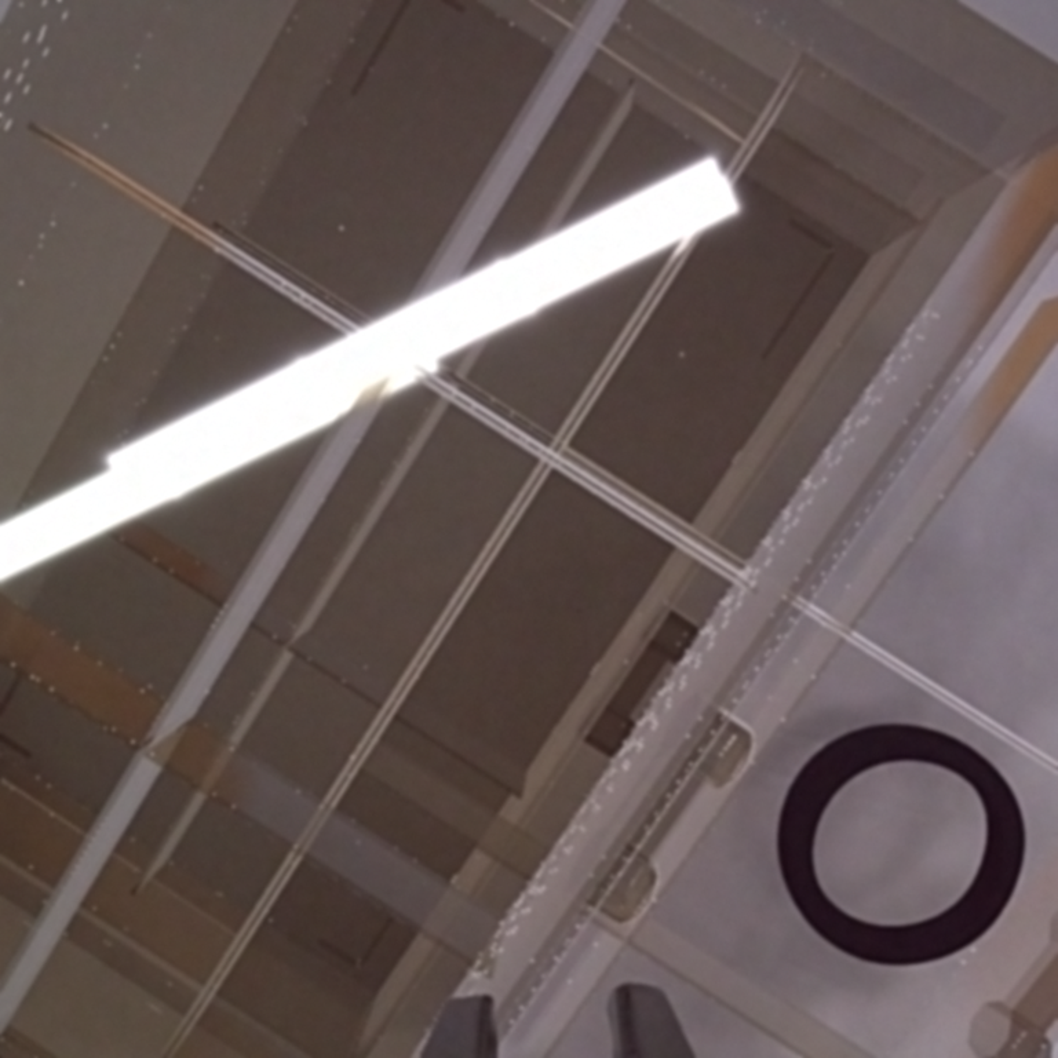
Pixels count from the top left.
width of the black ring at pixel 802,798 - 5 cm
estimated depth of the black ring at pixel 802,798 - 18 cm
